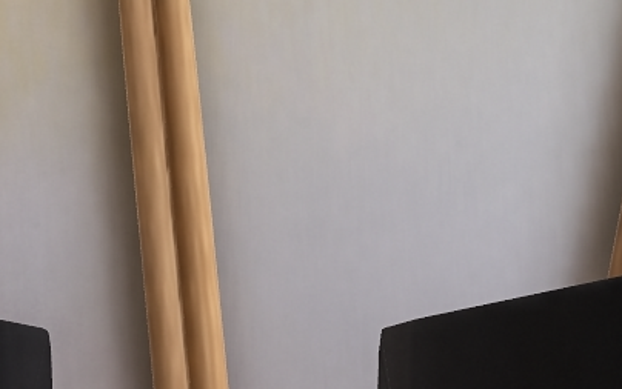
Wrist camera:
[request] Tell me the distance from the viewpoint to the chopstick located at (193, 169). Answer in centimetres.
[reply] Roughly 17.7 centimetres
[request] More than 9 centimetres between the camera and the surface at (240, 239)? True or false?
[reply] True
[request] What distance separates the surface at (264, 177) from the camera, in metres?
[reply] Roughly 0.183 metres
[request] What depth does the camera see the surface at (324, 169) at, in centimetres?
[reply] Roughly 18.4 centimetres
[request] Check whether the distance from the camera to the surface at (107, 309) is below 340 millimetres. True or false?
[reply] True
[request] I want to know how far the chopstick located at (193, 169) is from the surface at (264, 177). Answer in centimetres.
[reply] Roughly 1.4 centimetres
